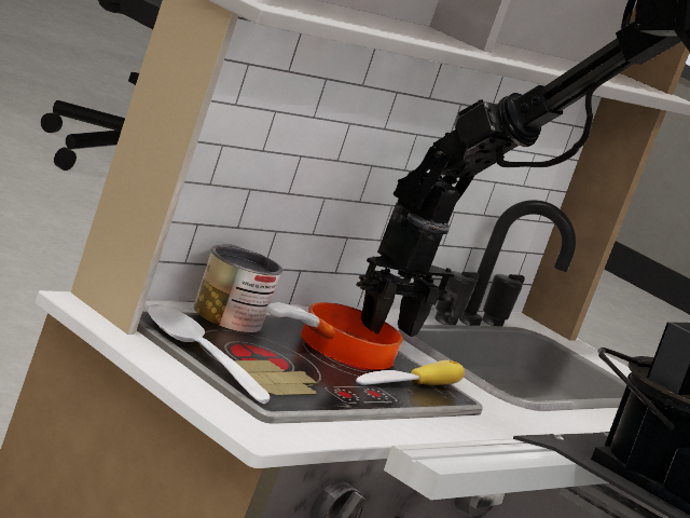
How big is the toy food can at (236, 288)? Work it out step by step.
Physical size ≈ 6.2 cm
Edges: (202, 277), (271, 300)
Size in pixels = sqrt((271 - 202)^2 + (300 - 277)^2) = 73 px
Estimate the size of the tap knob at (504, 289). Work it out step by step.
Physical size ≈ 4.9 cm
Edges: (495, 318), (510, 274)
Size in pixels = sqrt((510 - 495)^2 + (318 - 274)^2) = 46 px
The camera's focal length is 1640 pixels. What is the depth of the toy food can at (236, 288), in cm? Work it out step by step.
Depth = focal length * physical size / size in pixels = 1640 * 6.2 / 73 = 139.3 cm
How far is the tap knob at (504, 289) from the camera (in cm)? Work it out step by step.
Depth = focal length * physical size / size in pixels = 1640 * 4.9 / 46 = 174.7 cm
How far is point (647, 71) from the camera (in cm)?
174.0
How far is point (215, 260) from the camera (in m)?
1.405
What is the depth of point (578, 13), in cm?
169.2
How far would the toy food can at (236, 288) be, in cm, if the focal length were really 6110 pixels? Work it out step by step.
Depth = focal length * physical size / size in pixels = 6110 * 6.2 / 73 = 518.9 cm
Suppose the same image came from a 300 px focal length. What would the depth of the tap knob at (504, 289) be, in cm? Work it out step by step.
Depth = focal length * physical size / size in pixels = 300 * 4.9 / 46 = 32.0 cm
